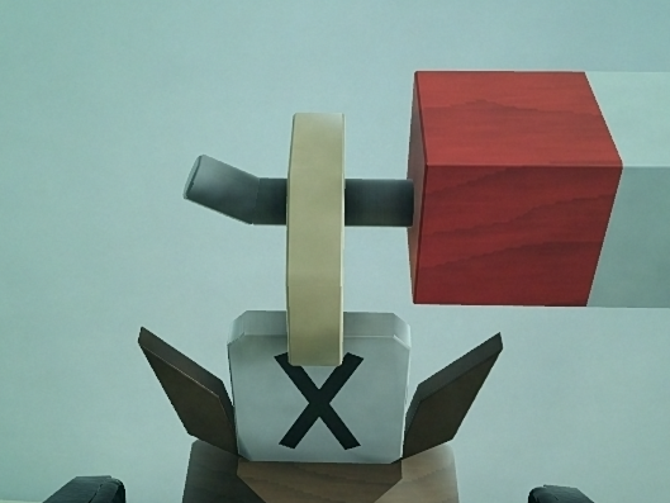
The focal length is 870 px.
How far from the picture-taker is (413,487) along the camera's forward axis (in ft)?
0.349

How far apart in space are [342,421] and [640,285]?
3.8 centimetres

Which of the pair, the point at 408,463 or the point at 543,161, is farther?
the point at 408,463

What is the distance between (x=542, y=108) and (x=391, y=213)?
16mm

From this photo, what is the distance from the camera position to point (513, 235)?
76mm

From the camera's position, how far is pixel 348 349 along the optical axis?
94 mm

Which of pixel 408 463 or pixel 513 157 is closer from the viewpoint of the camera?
pixel 513 157

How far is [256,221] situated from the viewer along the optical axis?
0.083 metres

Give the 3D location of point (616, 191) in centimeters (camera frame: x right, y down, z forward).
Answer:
(2.3, -0.5, 7.3)

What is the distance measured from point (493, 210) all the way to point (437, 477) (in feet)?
0.163

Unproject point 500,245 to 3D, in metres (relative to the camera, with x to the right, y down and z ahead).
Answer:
(0.014, -0.001, 0.077)

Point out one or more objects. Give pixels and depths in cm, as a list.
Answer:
- brown ball (286,466): 10.6 cm

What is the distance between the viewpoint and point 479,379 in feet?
0.320

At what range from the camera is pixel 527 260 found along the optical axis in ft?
0.256

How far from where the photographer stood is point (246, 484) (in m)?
0.104

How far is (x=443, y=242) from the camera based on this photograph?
77 mm

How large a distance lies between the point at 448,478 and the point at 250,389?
32 millimetres
